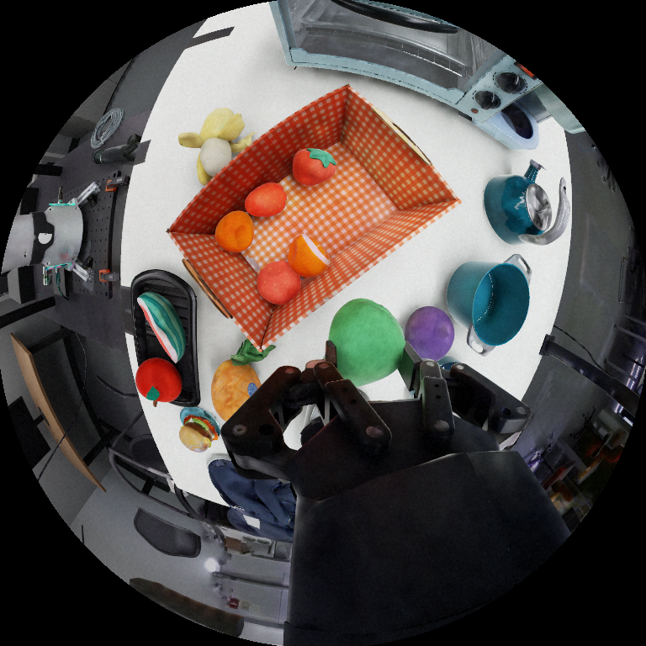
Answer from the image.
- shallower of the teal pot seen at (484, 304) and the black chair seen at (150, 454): The teal pot.
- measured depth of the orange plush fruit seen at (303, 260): 0.241 metres.
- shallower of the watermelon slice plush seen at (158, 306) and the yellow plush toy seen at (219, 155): The yellow plush toy.
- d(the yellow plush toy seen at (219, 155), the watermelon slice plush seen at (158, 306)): 0.238 metres.
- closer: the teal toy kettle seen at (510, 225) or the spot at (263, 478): The spot at (263, 478).
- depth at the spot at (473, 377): 0.101 metres.
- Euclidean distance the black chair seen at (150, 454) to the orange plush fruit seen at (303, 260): 1.541 metres.
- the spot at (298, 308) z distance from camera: 0.238 metres.
